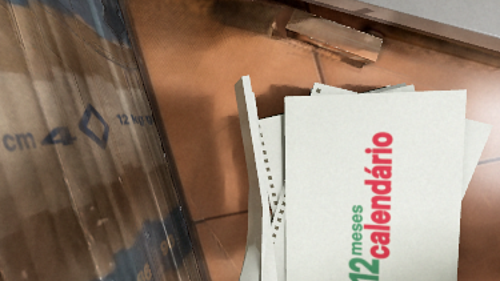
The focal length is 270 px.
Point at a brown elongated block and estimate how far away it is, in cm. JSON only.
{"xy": [354, 43], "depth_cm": 26.0}
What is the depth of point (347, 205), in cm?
23.8
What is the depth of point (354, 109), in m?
0.23
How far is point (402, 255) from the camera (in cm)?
23.1
